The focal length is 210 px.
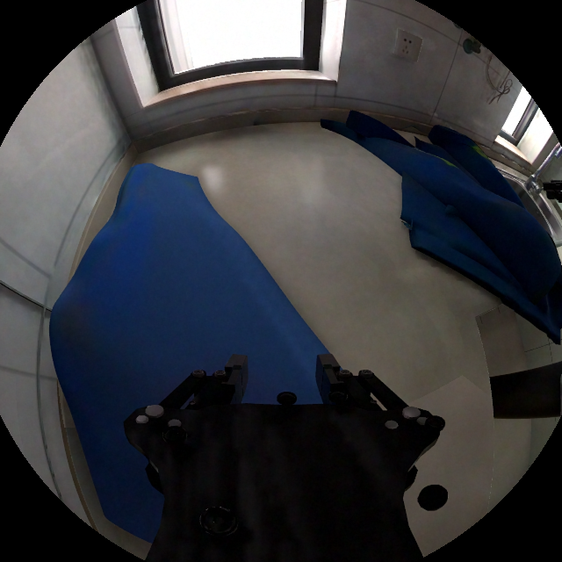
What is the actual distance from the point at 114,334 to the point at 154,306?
0.054 meters

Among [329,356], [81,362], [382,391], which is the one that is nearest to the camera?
[382,391]

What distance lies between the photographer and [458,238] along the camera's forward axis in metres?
0.293

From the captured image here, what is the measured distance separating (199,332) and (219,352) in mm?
26

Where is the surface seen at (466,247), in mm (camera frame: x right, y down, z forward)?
(338, -62, 284)

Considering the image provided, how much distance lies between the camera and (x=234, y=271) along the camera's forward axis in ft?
0.729

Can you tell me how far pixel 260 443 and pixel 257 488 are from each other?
0.047 feet

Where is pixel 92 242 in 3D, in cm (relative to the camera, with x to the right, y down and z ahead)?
(-25.8, -5.2, 21.1)

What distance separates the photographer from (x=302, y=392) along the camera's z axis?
6.68 inches

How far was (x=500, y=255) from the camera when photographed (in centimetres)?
27.2

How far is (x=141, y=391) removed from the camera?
15.0 centimetres

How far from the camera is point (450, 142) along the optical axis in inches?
15.08

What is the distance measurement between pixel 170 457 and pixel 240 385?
0.057 m

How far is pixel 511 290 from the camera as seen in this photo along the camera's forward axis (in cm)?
25.2

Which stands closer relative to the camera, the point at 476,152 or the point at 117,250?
the point at 117,250

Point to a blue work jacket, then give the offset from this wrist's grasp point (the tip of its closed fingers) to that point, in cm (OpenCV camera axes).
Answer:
(446, 228), offset (30.5, -14.5, 19.2)

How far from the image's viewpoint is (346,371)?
86mm

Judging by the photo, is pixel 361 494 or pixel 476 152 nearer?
pixel 361 494
